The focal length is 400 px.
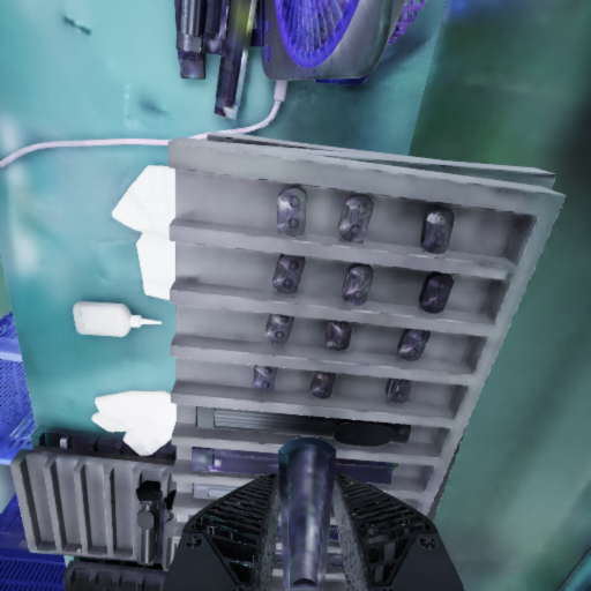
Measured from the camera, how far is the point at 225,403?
0.736 feet

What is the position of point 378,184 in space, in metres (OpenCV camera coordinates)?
(0.035, -0.048, 0.171)

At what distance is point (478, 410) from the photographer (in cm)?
49.6

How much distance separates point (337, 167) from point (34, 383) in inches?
18.78

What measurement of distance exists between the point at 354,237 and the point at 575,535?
69.8 centimetres

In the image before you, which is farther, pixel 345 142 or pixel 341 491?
pixel 345 142

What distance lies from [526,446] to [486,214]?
46.2 cm

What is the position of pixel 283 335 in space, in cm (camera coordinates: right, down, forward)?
(-0.6, 2.1, 20.9)

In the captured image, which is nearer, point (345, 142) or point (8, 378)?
point (345, 142)

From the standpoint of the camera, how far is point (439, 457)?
248 millimetres

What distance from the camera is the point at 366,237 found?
0.193 m

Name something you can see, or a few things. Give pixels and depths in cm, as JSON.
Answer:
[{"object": "gray tray", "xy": [501, 172], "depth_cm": 18.9}, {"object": "white cloth", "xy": [120, 412], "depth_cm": 47.6}, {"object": "long dark bar", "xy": [201, 455], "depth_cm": 24.6}]

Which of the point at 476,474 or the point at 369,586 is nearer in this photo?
the point at 369,586

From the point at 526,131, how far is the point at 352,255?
27.7 centimetres

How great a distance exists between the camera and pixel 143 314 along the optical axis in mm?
433

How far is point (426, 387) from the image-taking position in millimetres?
236

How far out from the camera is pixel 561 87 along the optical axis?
1.110ft

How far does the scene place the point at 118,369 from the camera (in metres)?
0.465
